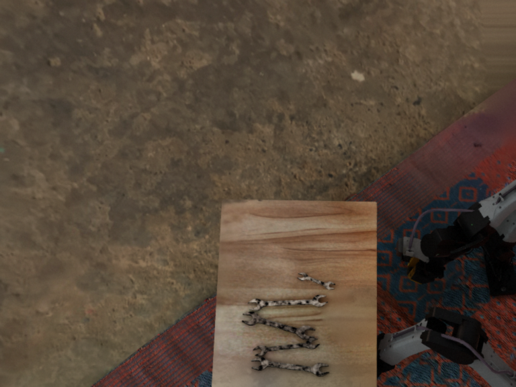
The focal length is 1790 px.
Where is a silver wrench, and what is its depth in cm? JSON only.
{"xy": [299, 368], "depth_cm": 406.8}
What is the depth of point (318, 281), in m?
4.189
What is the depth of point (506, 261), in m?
4.486
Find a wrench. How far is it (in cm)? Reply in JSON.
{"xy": [308, 344], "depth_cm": 410.0}
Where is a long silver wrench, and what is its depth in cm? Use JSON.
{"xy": [300, 332], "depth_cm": 411.4}
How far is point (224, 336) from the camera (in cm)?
412.2
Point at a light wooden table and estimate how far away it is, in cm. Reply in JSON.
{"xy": [334, 242], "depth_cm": 424.6}
